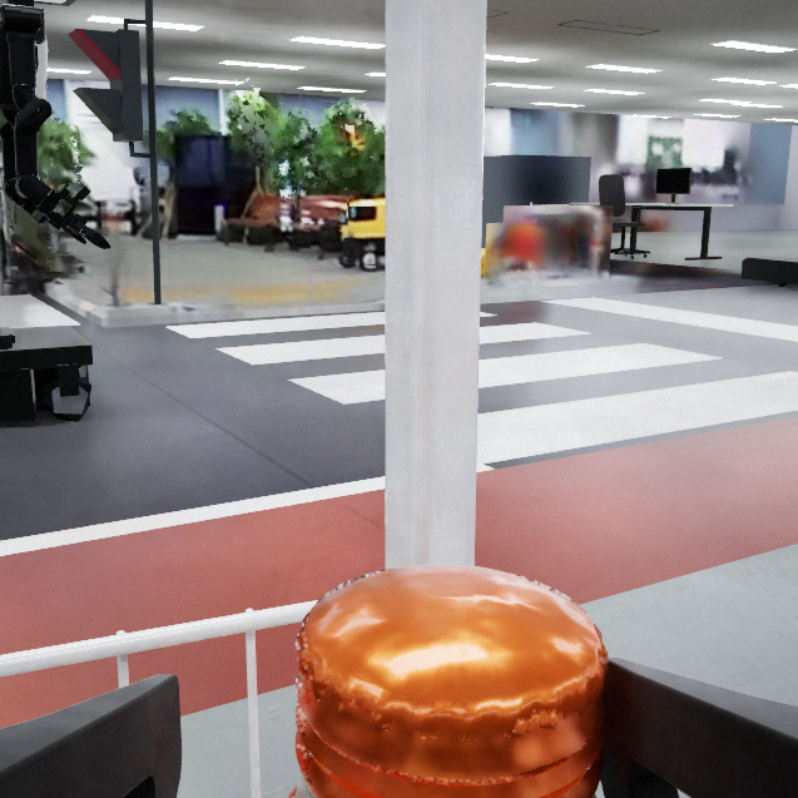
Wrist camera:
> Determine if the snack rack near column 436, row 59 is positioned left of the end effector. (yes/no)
No
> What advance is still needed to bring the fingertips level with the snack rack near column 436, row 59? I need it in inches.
About 2.6in
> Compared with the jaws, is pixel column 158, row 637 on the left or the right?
Left
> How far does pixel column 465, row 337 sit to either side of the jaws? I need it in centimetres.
Right 1.7cm
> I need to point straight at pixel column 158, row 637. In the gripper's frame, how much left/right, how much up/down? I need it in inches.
Left 1.7in / down 0.5in
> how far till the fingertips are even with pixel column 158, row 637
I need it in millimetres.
About 47mm
